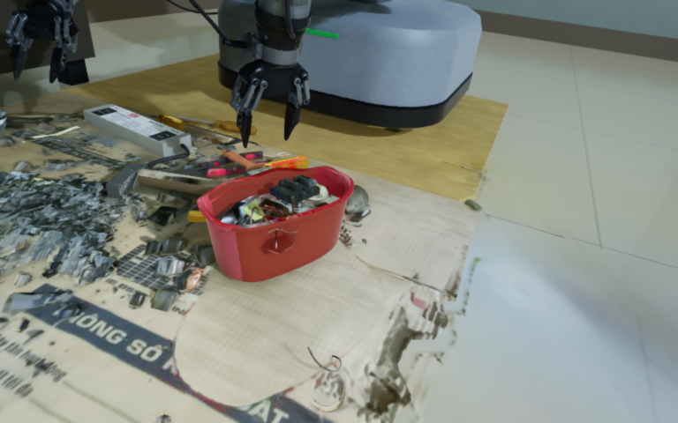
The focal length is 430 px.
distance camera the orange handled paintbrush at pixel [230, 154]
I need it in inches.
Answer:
About 30.1 inches
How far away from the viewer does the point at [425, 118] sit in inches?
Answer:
About 35.9 inches
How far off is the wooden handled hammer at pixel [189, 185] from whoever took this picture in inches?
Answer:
About 26.3 inches
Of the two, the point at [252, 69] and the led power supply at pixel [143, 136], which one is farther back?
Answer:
The led power supply at pixel [143, 136]
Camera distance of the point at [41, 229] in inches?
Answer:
About 21.7 inches
